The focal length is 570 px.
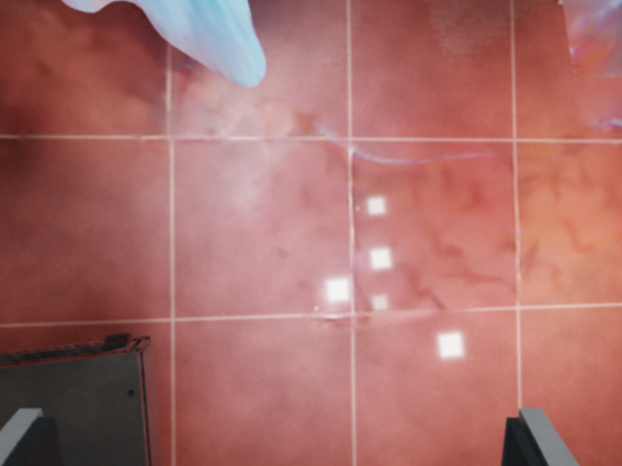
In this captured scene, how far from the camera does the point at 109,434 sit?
0.897m

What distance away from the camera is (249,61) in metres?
0.679

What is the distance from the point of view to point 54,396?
886 mm

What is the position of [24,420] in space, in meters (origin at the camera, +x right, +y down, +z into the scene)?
(-0.051, 0.033, 0.104)

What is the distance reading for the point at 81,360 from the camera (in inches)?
35.02

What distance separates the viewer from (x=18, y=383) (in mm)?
880

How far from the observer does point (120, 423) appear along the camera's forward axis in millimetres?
899

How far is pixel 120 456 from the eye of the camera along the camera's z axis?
900mm

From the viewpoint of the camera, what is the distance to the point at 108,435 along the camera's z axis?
897mm

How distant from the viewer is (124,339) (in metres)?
1.020

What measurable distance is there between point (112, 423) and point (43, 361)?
5.72 inches

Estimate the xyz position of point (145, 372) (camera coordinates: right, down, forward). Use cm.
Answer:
(-26.8, 22.3, 93.6)

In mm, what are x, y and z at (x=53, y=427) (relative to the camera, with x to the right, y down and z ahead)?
(-47, 35, 105)
